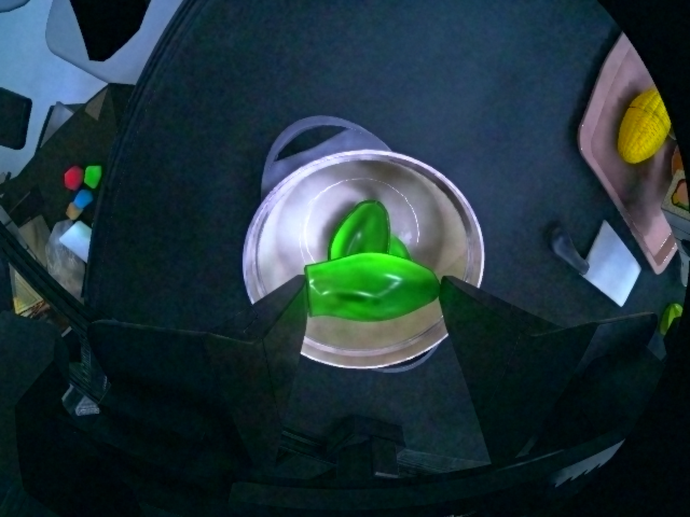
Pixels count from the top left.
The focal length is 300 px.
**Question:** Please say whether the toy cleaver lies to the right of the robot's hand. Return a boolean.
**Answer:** True

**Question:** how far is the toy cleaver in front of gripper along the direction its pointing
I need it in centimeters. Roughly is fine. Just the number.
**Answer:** 7

